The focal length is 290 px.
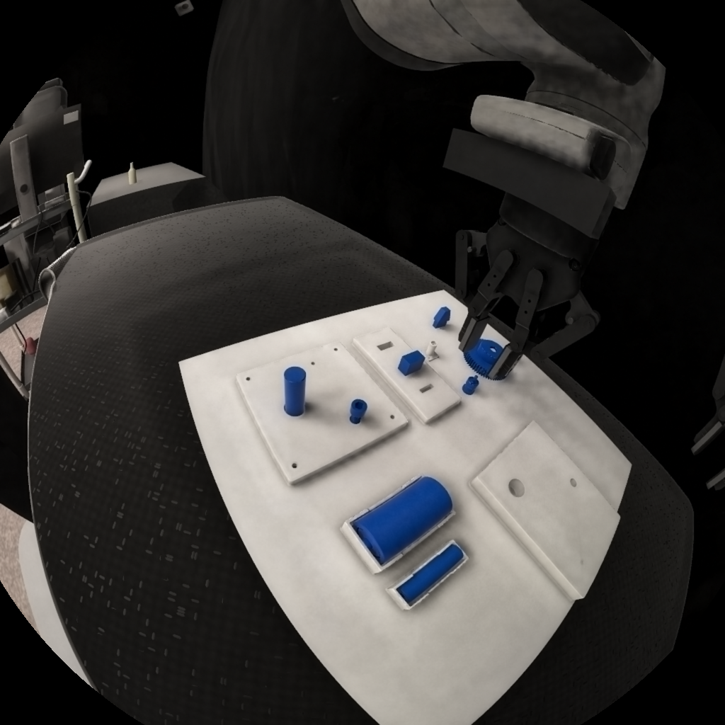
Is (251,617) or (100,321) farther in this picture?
(100,321)

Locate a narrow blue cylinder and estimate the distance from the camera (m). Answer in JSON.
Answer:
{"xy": [418, 588], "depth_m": 0.138}

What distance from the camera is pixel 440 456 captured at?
22.7 centimetres

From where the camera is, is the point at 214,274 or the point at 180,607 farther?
the point at 214,274

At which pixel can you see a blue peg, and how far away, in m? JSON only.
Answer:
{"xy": [290, 377], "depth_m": 0.197}

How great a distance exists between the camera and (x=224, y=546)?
152 millimetres

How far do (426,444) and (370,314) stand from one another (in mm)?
179

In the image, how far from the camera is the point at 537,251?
16.7 cm

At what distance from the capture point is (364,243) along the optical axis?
0.532 metres

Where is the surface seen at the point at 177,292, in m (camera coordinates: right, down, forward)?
(-0.251, -0.095, 0.333)

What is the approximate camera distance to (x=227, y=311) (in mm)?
322

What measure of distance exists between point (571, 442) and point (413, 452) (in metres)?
0.195

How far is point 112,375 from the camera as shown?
0.726 feet

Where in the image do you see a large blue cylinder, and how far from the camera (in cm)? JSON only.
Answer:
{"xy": [379, 532], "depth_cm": 14.6}

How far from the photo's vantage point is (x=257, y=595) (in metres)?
0.134

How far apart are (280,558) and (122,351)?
0.271 metres

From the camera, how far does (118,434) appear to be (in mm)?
183

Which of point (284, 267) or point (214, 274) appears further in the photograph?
point (284, 267)

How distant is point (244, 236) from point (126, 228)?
0.347 meters

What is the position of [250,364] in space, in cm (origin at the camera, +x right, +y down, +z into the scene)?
(-10.6, 0.2, 26.2)
